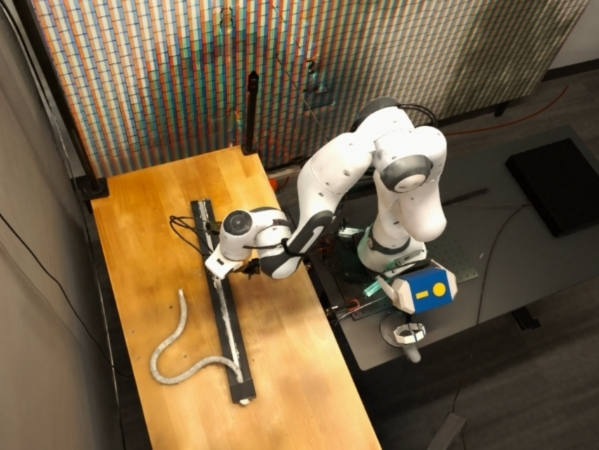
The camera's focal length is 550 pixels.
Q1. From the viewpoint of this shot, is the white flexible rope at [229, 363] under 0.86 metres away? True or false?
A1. False.

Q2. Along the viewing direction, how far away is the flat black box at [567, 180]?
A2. Around 2.0 metres.

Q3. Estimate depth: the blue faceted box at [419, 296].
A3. Around 1.6 metres.

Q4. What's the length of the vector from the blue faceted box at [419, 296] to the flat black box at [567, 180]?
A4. Around 0.8 metres.

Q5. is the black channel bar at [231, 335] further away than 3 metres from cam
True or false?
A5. False.

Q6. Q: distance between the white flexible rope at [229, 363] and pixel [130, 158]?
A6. Around 1.0 metres.

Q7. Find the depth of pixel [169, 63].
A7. Around 1.9 metres.

